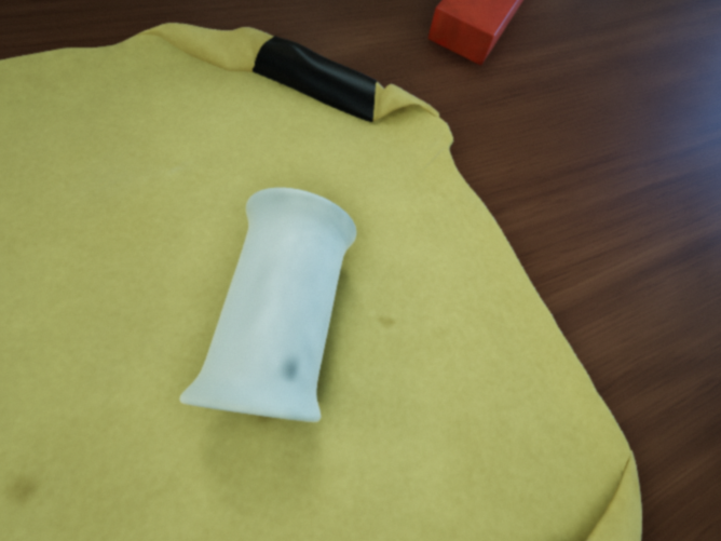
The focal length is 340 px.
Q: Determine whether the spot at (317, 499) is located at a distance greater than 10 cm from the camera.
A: no
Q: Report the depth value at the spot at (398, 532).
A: 7.8 cm
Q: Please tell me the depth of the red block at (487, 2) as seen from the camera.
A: 15.3 cm
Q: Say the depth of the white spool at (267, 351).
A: 6.8 cm
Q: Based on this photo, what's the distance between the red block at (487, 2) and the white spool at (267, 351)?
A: 17.7 cm
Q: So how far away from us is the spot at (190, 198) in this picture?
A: 11.1 cm
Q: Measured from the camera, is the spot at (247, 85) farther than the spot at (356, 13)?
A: no
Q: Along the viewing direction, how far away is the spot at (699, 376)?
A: 10.3 cm
